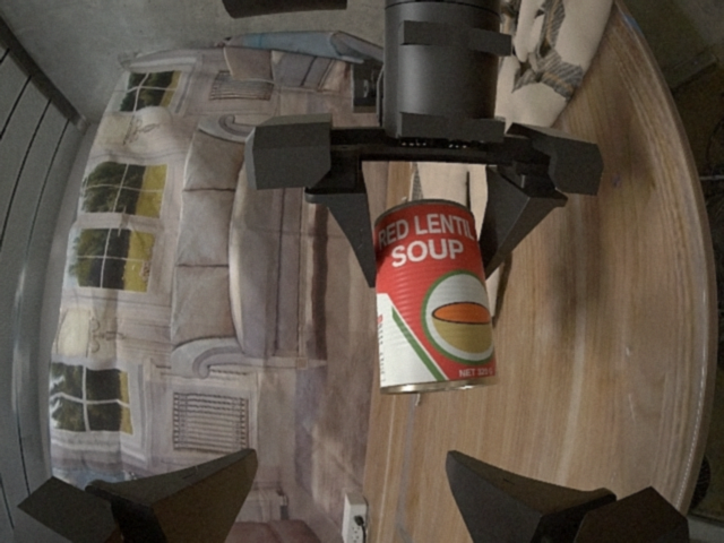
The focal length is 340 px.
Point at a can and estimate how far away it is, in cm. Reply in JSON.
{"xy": [431, 346], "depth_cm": 15.4}
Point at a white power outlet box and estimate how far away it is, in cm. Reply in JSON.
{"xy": [354, 527], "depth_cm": 66.2}
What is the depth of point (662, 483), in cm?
12.1
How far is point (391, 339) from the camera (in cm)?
16.8
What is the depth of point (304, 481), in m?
0.707
